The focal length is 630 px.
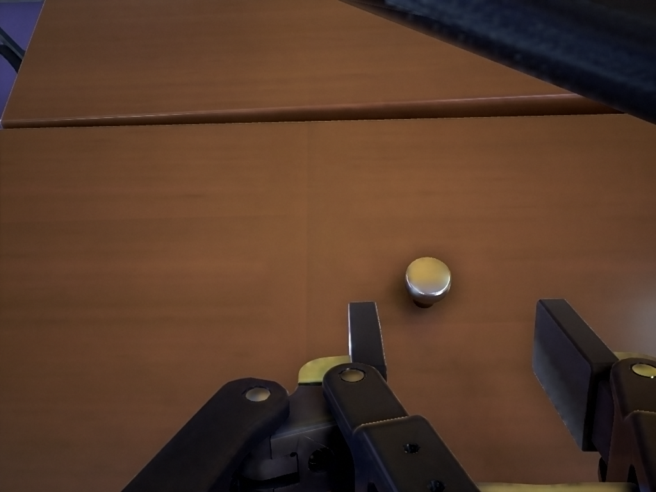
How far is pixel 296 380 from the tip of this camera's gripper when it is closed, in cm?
5.9

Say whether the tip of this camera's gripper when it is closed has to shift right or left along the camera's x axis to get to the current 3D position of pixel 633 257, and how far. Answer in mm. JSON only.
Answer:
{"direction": "right", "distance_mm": 76}

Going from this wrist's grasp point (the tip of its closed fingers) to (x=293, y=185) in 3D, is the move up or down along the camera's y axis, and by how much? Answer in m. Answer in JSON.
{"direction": "up", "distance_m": 0.047}

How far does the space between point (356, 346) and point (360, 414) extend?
3.2 cm

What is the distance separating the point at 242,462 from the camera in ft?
0.38

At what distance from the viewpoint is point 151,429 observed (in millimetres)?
195

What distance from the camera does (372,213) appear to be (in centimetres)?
23.9

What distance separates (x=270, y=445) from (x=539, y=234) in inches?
6.01

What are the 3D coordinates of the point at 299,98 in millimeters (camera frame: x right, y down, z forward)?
(-12, -64, 271)

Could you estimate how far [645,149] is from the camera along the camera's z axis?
0.829 ft

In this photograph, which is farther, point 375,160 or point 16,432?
point 375,160

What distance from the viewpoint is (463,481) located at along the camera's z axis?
86 mm

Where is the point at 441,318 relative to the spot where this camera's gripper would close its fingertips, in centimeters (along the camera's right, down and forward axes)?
(0.5, 0.2, 4.4)

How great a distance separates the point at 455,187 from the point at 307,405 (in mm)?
144

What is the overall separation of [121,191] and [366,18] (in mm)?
142

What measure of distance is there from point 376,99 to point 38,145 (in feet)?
0.47

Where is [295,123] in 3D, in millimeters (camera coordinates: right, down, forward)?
(-14, -52, 266)

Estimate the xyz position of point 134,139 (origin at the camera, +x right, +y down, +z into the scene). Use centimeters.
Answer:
(-8.2, -4.5, 26.4)

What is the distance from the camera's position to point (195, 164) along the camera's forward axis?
255 mm

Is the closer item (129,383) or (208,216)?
(129,383)

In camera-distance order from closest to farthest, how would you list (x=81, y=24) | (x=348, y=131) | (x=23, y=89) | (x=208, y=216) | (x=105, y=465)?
(x=105, y=465), (x=208, y=216), (x=348, y=131), (x=23, y=89), (x=81, y=24)

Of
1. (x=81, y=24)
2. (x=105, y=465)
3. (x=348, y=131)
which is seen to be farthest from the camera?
(x=81, y=24)

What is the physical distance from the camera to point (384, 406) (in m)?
0.11

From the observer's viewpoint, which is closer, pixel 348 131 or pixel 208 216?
pixel 208 216

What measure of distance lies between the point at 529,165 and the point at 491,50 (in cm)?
23.7

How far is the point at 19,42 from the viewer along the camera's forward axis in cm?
95.8

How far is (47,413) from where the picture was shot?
19.9 centimetres
